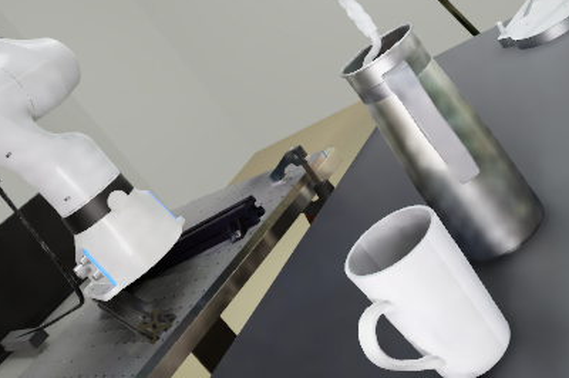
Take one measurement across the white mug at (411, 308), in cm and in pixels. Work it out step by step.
True size ≈ 10.8 cm
Edges: (360, 343), (473, 269)
Size in pixels = √((473 − 360)² + (343 − 269)²) = 135 px
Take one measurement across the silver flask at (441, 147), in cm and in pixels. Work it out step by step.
True size ≈ 8.9 cm
Edges: (405, 173), (481, 119)
Size in pixels = √((481 − 405)² + (173 − 119)²) = 93 px
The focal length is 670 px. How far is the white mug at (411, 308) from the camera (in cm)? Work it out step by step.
Distance = focal length × true size ÷ size in pixels = 670 × 10.8 ÷ 135 = 53.6 cm
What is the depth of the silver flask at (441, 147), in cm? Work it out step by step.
Distance = focal length × true size ÷ size in pixels = 670 × 8.9 ÷ 93 = 64.1 cm
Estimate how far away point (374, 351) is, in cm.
49.3
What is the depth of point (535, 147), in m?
0.79
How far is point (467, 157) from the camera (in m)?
0.58
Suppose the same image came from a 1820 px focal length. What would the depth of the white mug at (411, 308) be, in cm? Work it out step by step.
Distance = focal length × true size ÷ size in pixels = 1820 × 10.8 ÷ 135 = 145.6 cm
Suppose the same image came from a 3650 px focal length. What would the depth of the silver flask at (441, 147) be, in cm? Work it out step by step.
Distance = focal length × true size ÷ size in pixels = 3650 × 8.9 ÷ 93 = 349.3 cm
